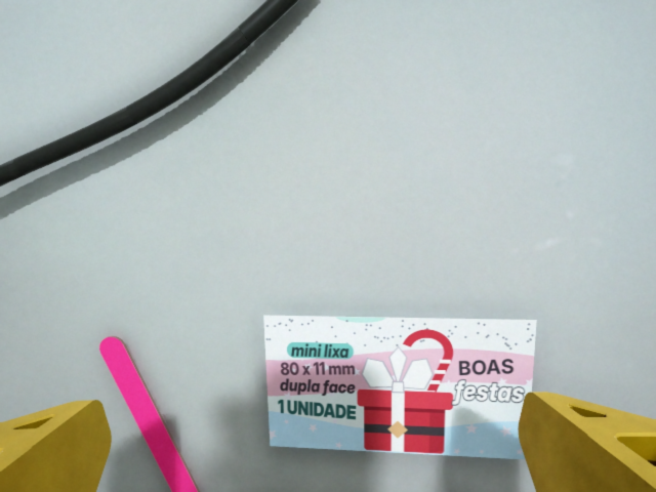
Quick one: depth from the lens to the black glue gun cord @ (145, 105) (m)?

0.120 m

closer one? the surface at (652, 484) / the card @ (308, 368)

The surface at (652, 484)

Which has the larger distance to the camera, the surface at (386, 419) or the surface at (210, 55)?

The surface at (386, 419)

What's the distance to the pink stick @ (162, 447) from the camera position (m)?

0.151 m

